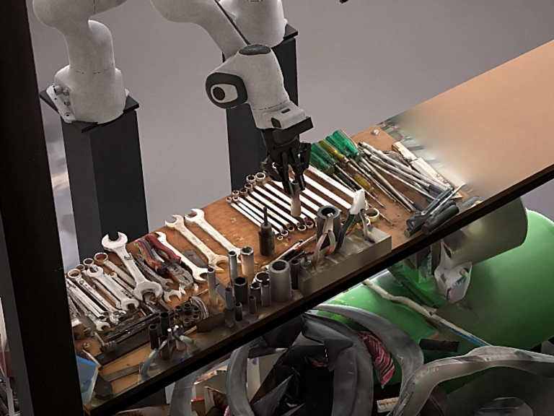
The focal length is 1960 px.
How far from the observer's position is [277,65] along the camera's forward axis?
432.0 centimetres

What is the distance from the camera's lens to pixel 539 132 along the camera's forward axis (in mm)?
4759

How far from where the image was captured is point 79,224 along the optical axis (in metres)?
5.134

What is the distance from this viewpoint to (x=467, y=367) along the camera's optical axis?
489.8cm

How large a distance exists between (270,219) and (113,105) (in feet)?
1.908

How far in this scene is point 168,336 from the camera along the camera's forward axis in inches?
162.33

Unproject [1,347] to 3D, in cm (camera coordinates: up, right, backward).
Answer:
(-29.3, -58.0, -412.1)

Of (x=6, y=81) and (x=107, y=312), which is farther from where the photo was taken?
(x=107, y=312)

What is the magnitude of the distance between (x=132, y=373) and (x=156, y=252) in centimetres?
39.9

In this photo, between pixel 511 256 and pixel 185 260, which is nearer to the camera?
pixel 185 260

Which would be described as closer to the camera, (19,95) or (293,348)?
(19,95)

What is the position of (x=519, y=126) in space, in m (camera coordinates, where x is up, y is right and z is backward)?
(0.198, 0.590, -4.781)

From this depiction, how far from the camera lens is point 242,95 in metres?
4.328

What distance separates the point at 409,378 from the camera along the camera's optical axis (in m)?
4.861

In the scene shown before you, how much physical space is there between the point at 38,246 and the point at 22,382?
0.347 meters

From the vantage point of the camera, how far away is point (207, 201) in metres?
6.316

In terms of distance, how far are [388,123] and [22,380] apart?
131.2cm
